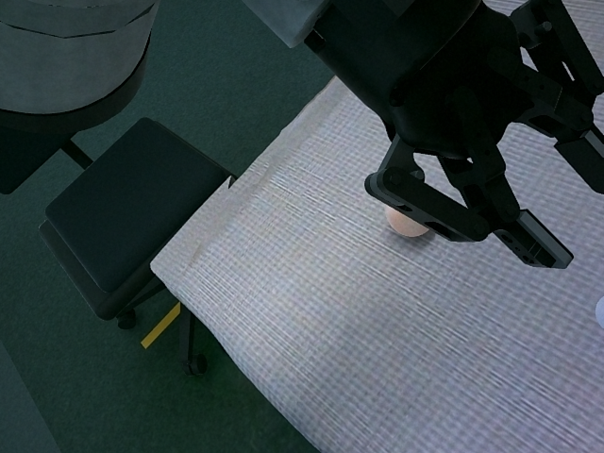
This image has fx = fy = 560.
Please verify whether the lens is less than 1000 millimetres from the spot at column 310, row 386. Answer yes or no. yes
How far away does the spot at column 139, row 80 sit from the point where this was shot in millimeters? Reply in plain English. 299 millimetres.
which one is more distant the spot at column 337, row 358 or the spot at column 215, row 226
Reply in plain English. The spot at column 215, row 226 is more distant.
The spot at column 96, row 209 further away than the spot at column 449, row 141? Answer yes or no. yes
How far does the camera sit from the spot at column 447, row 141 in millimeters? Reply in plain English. About 261 millimetres.
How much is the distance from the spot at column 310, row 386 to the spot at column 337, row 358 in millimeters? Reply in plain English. The distance is about 43 millimetres.
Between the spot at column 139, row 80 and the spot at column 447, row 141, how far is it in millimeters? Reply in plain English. About 165 millimetres.
